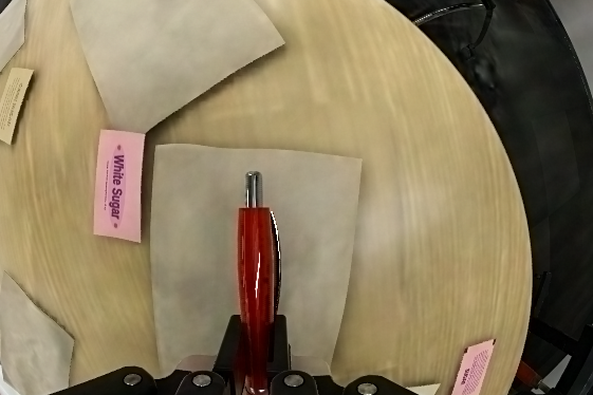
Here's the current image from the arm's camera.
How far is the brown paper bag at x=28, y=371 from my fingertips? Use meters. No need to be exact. 0.27
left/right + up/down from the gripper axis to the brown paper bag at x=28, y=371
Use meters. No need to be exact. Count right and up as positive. [-0.24, -0.11]
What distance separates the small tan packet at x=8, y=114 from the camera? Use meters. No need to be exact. 0.12
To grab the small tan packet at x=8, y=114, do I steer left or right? left
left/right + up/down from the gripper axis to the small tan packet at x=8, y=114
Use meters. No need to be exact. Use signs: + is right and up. [-0.21, 0.13]
